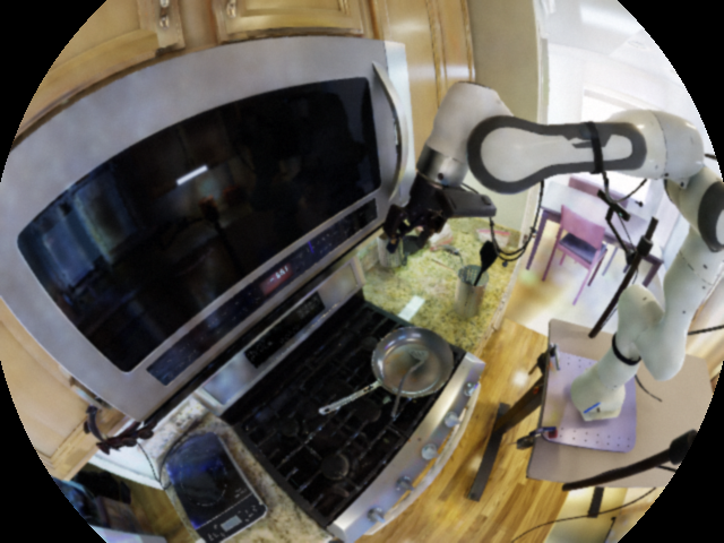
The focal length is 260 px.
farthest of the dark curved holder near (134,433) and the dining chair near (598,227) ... The dining chair.
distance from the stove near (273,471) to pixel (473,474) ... 124 cm.
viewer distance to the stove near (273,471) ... 59 cm.
